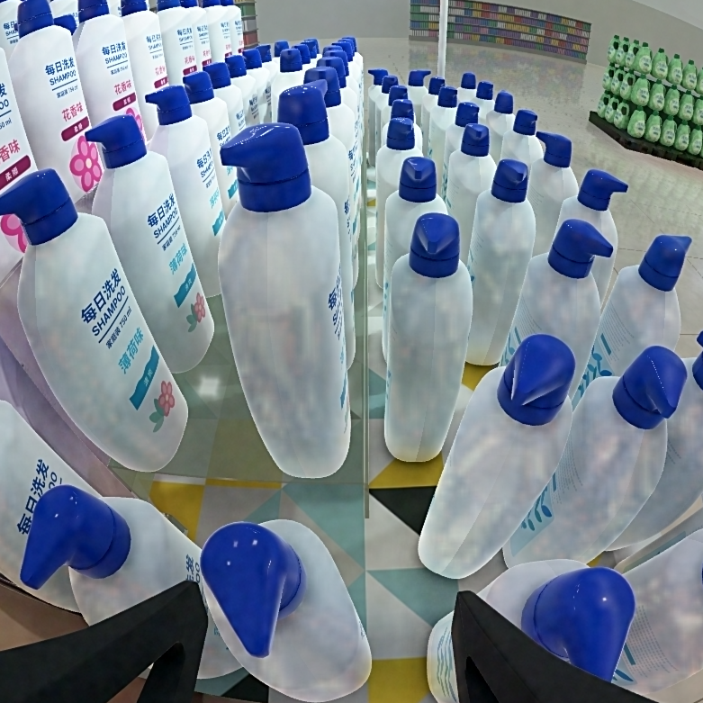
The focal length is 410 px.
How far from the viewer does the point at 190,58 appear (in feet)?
1.60

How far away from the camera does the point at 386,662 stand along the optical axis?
271 millimetres

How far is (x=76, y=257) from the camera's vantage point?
196 millimetres

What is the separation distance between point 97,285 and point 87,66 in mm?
291

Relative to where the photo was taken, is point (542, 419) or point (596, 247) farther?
point (596, 247)

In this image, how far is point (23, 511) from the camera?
6.18 inches

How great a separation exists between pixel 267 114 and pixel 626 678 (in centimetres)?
86.7

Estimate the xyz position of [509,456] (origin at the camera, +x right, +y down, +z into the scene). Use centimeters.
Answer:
(8.1, 5.5, 19.8)

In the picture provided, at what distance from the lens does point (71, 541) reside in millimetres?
123

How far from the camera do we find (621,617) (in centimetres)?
9.4

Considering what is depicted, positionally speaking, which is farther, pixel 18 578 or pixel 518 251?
pixel 518 251

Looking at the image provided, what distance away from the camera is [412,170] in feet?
1.08

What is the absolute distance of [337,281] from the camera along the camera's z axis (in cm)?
21.2

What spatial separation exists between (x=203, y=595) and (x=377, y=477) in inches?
8.94

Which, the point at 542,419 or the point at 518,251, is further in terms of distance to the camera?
the point at 518,251

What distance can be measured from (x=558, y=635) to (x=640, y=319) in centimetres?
27.0

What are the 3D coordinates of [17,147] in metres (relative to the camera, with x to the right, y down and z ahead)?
(-0.261, -0.156, 0.217)

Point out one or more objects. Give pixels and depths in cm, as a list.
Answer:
- white pump bottle (309, 360): 20.7 cm
